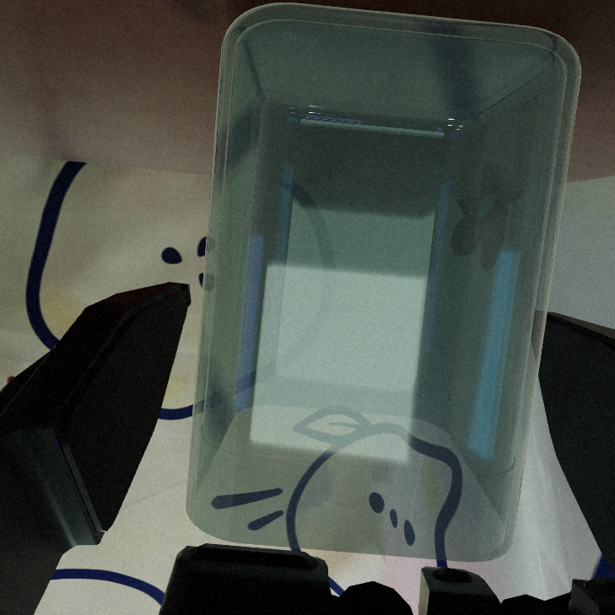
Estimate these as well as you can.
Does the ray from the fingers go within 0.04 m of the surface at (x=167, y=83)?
no
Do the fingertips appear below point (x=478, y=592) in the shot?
No.
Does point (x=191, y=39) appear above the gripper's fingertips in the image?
Yes.
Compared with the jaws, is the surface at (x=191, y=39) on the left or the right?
Relative to the end effector, the surface at (x=191, y=39) falls on the left.
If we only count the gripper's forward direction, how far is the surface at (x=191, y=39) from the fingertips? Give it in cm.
The forward distance from the fingertips along the approach axis to the surface at (x=191, y=39) is 2.5 cm.
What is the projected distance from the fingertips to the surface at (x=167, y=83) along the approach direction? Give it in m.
For the fingertips to be even with the surface at (x=167, y=83), the arm must advance 0.057 m.
